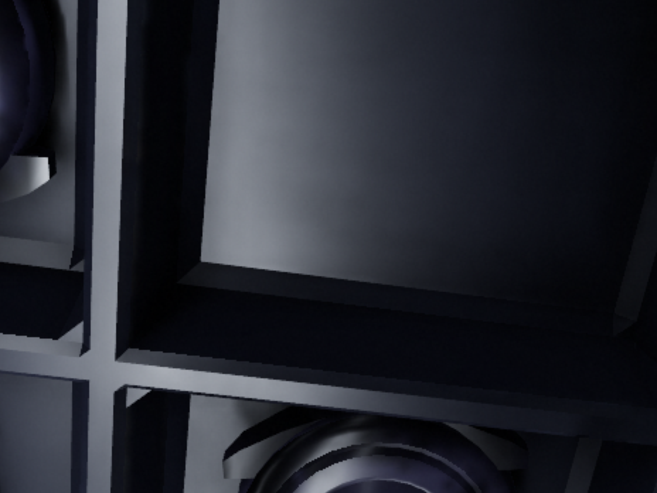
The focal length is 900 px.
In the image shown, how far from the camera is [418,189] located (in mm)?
114

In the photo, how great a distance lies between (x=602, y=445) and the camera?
12.3cm

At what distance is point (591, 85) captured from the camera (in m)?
0.108

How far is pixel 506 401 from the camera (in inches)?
4.14

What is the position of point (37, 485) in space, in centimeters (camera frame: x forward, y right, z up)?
(13.1, -4.1, -3.4)

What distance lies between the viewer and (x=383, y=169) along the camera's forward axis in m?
0.113

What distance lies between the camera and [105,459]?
109 mm

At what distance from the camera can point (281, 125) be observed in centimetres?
11.1

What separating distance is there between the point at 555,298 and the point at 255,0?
2.11 inches

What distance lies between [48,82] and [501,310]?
6.2 centimetres

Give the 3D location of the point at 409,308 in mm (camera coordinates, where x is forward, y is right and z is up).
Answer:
(118, 11, -8)

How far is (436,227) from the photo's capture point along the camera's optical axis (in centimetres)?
11.5

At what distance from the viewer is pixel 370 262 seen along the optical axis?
11.7 cm

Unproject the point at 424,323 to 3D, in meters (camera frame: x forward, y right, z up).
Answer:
(0.116, 0.013, -0.010)
